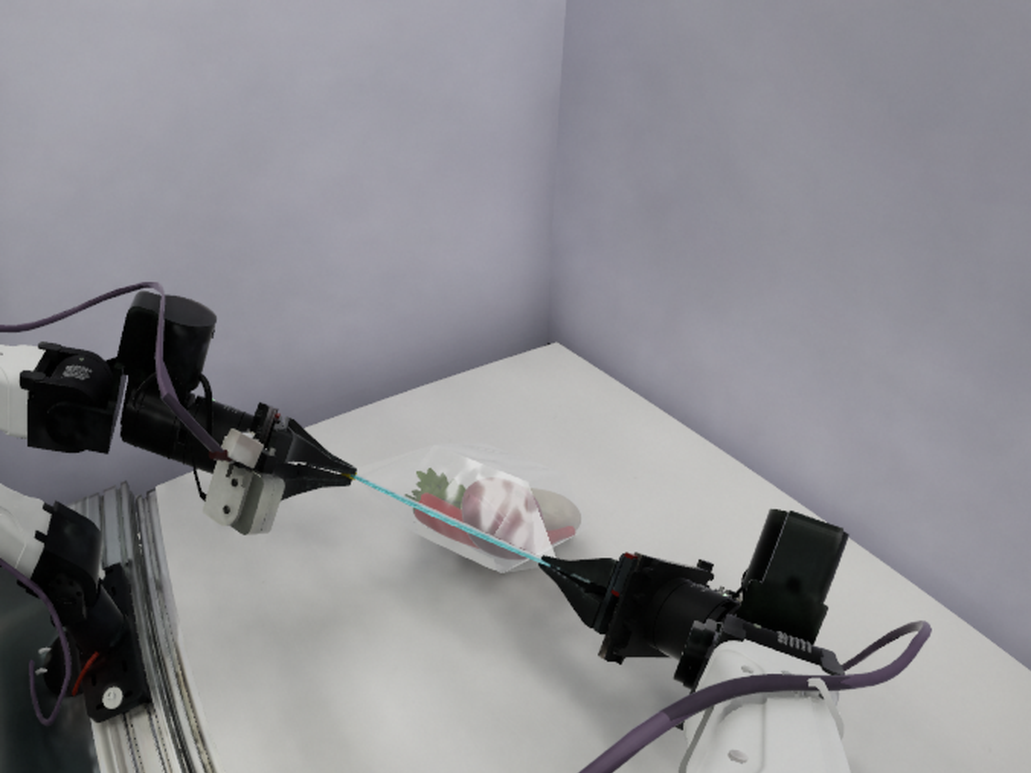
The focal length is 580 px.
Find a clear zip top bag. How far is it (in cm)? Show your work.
Pixel: (444, 479)
Edge pixels: (373, 463), (571, 537)
Apparent size = √((571 − 373)² + (537 − 463)²) = 211 px
Actual size ≈ 20.3 cm
Depth = focal length × actual size ÷ apparent size = 580 × 20.3 ÷ 211 = 55.8 cm
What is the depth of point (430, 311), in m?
0.870
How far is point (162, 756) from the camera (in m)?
0.370
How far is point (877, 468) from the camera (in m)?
0.619
